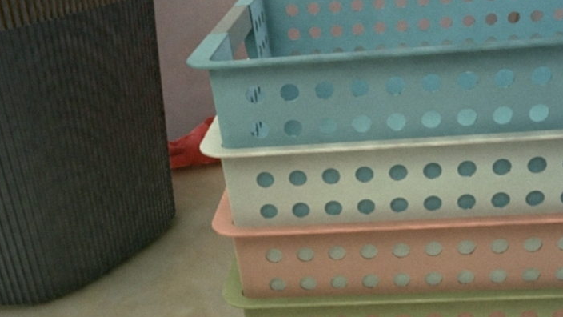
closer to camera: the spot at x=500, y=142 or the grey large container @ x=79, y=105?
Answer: The spot at x=500, y=142 is nearer.
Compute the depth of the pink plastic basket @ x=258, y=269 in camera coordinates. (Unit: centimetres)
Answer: About 32.7 cm.
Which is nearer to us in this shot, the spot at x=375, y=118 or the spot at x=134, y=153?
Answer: The spot at x=375, y=118 is closer to the camera.
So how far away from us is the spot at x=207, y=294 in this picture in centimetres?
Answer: Maybe 50.3 cm.
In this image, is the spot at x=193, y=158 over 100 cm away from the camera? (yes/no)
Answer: no
